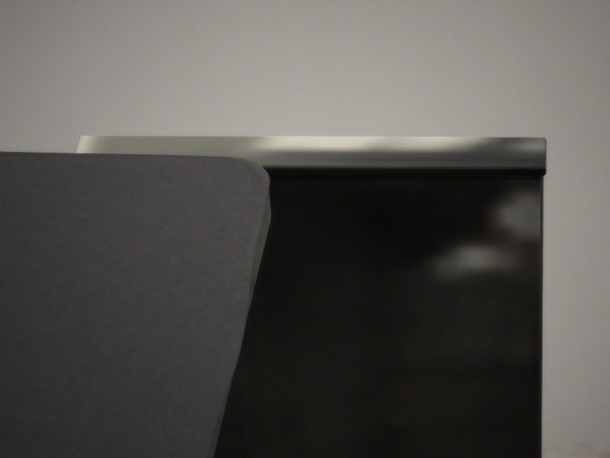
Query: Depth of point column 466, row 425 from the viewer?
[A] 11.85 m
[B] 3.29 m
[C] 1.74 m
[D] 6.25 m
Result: C
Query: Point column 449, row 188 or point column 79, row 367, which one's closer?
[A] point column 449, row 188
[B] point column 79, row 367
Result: B
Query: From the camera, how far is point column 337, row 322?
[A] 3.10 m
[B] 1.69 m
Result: B
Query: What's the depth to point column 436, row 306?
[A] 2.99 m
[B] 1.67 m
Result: B
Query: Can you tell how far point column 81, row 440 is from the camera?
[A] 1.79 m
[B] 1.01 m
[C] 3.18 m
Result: B
